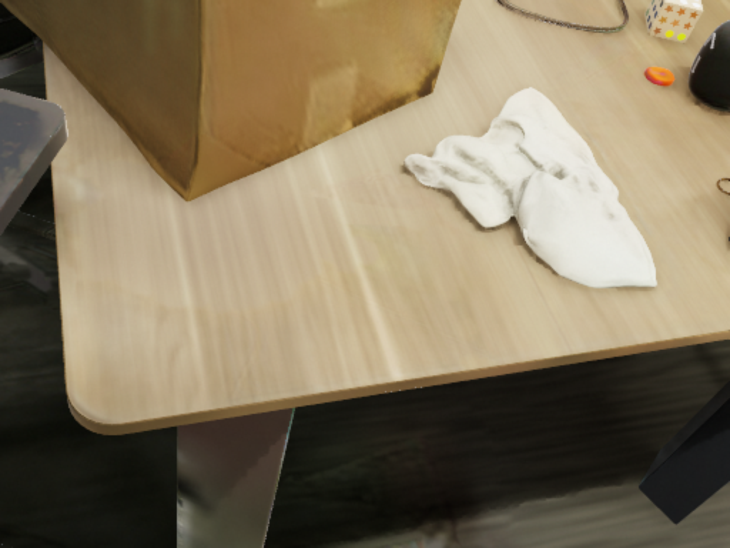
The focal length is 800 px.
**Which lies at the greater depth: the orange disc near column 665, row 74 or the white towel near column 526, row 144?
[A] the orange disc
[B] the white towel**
A

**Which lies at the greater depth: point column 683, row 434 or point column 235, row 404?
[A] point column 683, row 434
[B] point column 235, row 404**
A

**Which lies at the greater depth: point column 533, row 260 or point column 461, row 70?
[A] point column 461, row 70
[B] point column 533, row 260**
A

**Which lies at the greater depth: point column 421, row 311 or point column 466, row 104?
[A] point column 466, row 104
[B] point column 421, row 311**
A

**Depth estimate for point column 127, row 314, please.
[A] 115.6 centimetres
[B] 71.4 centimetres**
B

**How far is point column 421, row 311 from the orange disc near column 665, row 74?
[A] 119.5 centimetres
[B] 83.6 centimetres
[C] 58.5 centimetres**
C

